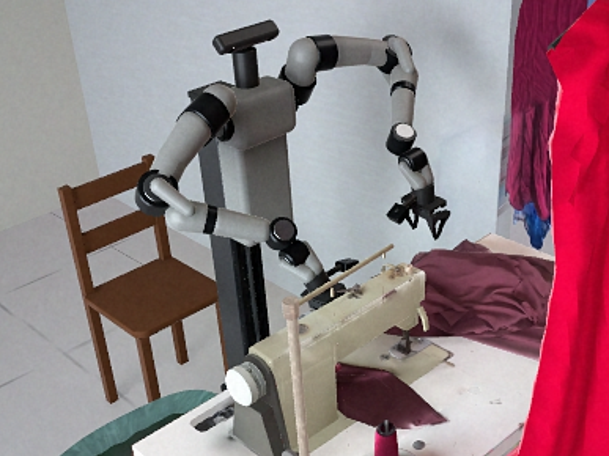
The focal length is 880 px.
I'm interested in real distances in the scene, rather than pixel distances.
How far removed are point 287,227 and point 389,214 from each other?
32.7cm

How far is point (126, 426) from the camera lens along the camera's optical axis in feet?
7.020

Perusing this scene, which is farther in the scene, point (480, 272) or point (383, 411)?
point (480, 272)

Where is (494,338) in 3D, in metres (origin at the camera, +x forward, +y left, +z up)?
(2.022, -0.442, -0.257)

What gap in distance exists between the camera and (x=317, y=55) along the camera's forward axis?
7.084 feet

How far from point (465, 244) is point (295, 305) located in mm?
1248

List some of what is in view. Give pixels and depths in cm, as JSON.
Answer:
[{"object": "sewing machine handwheel", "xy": [250, 381], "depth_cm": 163.2}, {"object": "cream sewing machine", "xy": [369, 316], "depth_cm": 180.5}]

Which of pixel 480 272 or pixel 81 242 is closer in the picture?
pixel 480 272

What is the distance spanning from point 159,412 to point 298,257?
1.915 feet

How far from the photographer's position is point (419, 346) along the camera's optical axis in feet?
6.614

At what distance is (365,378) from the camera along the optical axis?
1.893 meters

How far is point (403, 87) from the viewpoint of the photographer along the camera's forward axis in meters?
2.222

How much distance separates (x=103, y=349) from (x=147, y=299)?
30.4 centimetres

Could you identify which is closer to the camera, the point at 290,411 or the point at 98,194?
the point at 290,411

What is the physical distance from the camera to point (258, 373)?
1.651 m

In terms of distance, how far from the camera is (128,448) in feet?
6.827

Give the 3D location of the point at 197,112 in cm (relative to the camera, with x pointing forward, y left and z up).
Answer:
(193.9, 23.4, 25.2)

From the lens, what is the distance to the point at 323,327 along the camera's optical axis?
1.734m
